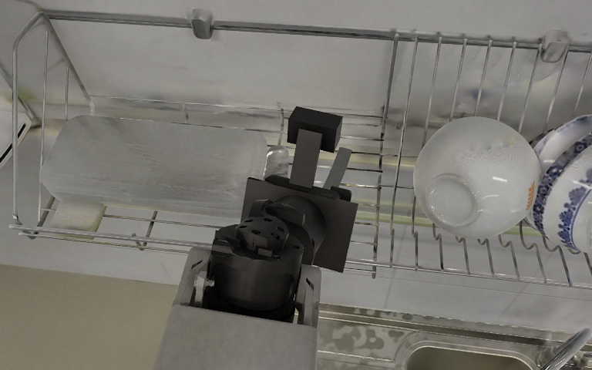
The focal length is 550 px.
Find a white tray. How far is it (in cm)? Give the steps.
Position in the image: (210, 176)
Edges: (47, 154), (262, 177)
Span in pixels = sqrt((262 - 47)^2 + (177 - 154)^2) = 216 px
Real span: about 26.8 cm
Distance from the camera = focal length * real span / span in pixels = 550 * 26.8 / 216 = 68.2 cm
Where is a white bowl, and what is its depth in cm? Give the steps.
Position in the image: (472, 195)
Edges: (432, 222), (520, 134)
Span in pixels = sqrt((520 - 432)^2 + (222 - 134)^2) = 124 px
Real span: about 13.1 cm
Distance from the camera = focal length * real span / span in pixels = 550 * 13.1 / 124 = 58.1 cm
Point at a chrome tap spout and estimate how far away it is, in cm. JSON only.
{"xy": [583, 334], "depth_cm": 96.2}
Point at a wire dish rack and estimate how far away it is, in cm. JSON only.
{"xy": [549, 51], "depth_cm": 58.1}
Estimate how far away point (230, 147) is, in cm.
68.8
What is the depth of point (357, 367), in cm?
122.8
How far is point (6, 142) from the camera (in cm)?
79.8
